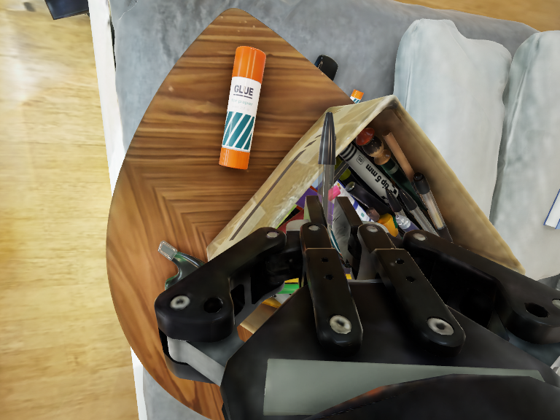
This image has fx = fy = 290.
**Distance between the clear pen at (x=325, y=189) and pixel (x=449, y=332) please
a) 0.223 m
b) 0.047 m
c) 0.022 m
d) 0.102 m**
d)

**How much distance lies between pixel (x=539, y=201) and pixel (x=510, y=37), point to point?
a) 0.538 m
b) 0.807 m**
a)

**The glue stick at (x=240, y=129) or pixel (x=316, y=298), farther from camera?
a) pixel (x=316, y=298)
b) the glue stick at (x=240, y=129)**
b)

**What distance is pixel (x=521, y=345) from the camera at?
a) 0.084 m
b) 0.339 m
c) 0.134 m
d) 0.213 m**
a)

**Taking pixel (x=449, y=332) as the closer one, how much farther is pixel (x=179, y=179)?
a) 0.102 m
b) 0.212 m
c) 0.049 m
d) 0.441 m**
b)

